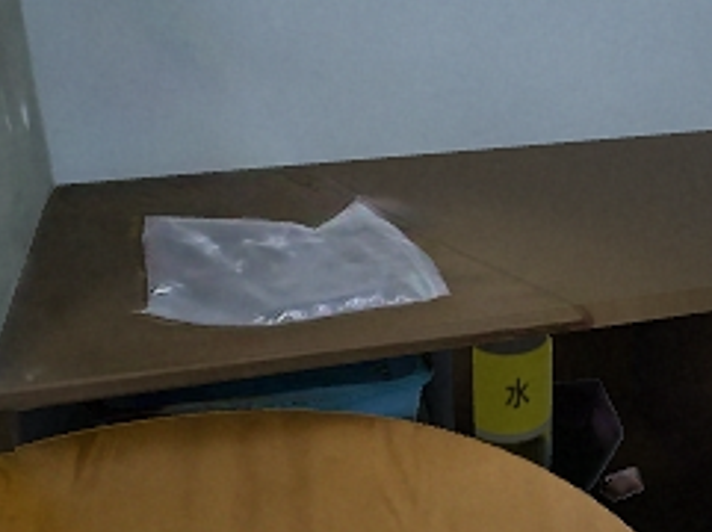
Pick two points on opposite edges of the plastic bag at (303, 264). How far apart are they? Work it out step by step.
Physical span ≈ 21.5 cm
Opposite edges: (148, 276), (428, 256)
Apparent span = √((428 − 148)² + (276 − 256)²) = 281 px
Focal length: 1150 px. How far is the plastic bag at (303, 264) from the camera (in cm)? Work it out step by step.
Distance = focal length × physical span ÷ apparent span = 1150 × 21.5 ÷ 281 = 88.0 cm
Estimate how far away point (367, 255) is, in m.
0.91
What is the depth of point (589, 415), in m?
1.10
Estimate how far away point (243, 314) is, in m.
0.83
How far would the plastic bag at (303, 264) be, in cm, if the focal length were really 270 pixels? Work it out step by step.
Distance = focal length × physical span ÷ apparent span = 270 × 21.5 ÷ 281 = 20.7 cm
